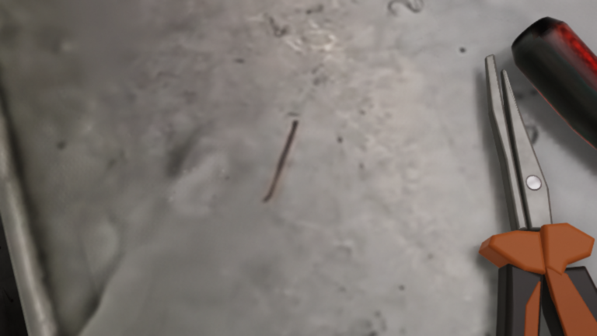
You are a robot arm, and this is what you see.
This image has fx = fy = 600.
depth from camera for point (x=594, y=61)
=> Roughly 27.1 centimetres.
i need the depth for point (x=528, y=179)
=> 26.7 centimetres, roughly.
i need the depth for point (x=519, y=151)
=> Close to 27.2 centimetres.
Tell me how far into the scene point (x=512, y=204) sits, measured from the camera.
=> I'd estimate 26.5 centimetres.
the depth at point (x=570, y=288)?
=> The camera is 24.8 centimetres from point (x=570, y=288).
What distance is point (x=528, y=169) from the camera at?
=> Close to 26.9 centimetres.
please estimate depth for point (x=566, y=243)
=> I'd estimate 25.4 centimetres.
